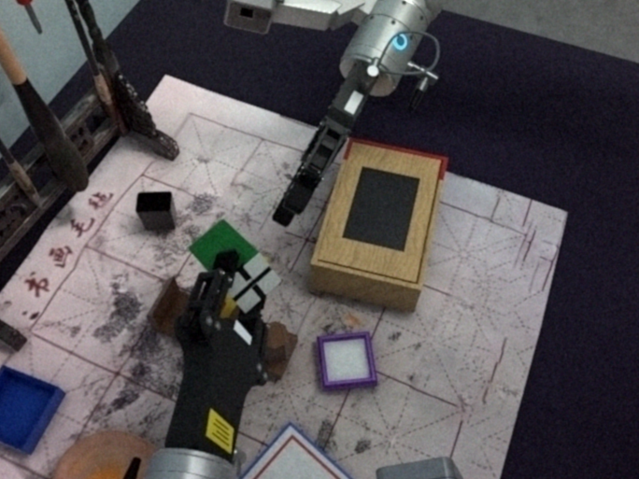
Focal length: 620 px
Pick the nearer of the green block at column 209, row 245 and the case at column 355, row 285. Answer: green block
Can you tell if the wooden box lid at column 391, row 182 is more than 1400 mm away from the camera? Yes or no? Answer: no
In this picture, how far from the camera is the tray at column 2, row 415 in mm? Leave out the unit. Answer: 542
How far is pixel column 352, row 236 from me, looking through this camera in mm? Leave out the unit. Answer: 586
